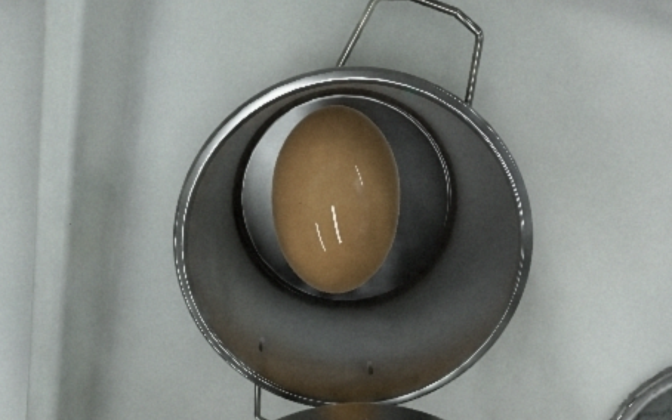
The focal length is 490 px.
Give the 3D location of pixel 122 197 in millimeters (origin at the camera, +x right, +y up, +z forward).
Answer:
(-84, 4, 194)

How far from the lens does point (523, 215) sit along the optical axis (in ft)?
0.426

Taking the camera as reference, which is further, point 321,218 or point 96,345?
point 96,345

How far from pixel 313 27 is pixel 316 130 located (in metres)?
0.049

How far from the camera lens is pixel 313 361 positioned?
0.526ft

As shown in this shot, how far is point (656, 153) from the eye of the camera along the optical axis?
196 mm

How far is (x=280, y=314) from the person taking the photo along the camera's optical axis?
182 mm

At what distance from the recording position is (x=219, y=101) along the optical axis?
189 mm

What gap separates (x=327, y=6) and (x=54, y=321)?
0.501ft

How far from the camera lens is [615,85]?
190 millimetres

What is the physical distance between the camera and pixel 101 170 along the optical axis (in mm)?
182

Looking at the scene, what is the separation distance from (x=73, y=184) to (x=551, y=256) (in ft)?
0.606

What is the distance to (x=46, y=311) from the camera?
0.589 ft

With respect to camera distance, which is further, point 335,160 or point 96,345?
point 96,345

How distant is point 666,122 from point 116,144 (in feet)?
0.677

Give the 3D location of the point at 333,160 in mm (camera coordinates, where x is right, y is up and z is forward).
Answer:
(-1, 14, 152)

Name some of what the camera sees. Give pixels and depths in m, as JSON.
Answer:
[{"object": "egg", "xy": [338, 252], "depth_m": 0.155}]
